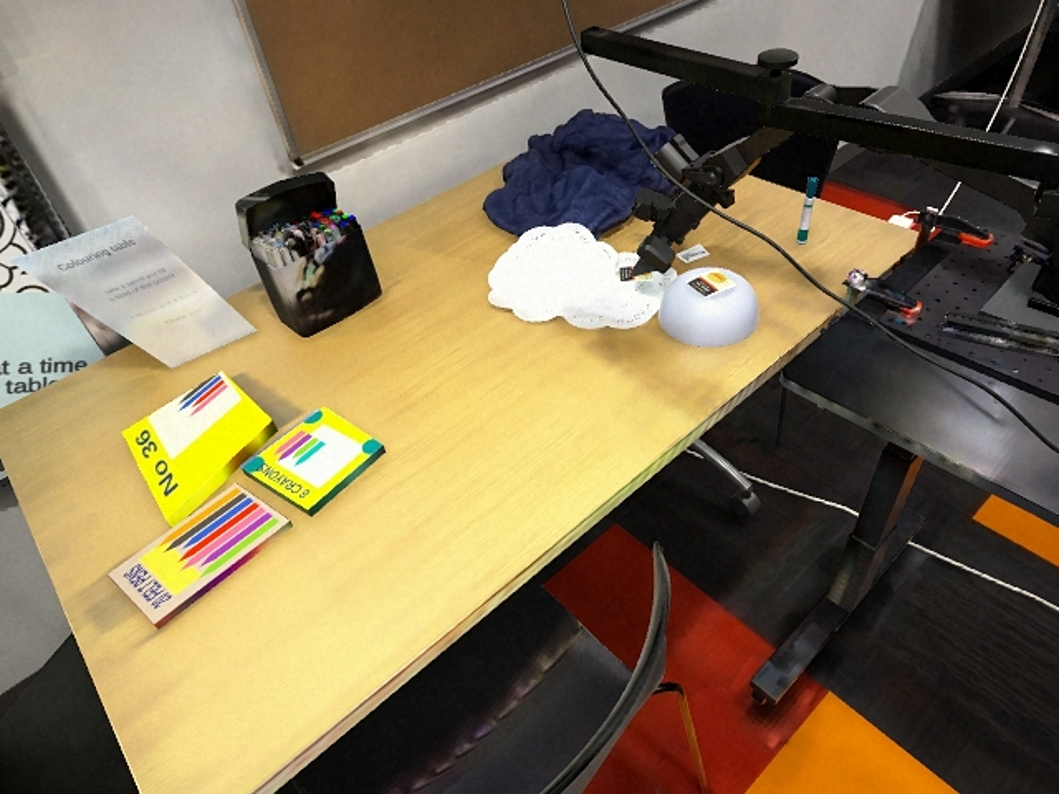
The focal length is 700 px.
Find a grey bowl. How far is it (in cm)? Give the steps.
Location: (730, 313)
Opposite edges: (658, 307), (759, 307)
Apparent span = 759 - 658 = 101 px
Real span ≈ 16.5 cm
Depth = focal length * real span / apparent span = 700 * 16.5 / 101 = 114.4 cm
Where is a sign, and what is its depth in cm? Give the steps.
Location: (194, 321)
Opposite edges: (110, 327), (165, 245)
Apparent span = sqrt((165 - 110)^2 + (327 - 245)^2) = 99 px
Real span ≈ 16.9 cm
Depth = focal length * real span / apparent span = 700 * 16.9 / 99 = 119.5 cm
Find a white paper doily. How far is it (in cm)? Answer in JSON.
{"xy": [613, 308], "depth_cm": 126.9}
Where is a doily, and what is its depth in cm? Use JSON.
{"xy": [541, 290], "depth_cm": 132.9}
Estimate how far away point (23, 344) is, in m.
1.26
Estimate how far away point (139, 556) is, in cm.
95.9
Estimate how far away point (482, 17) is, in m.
1.54
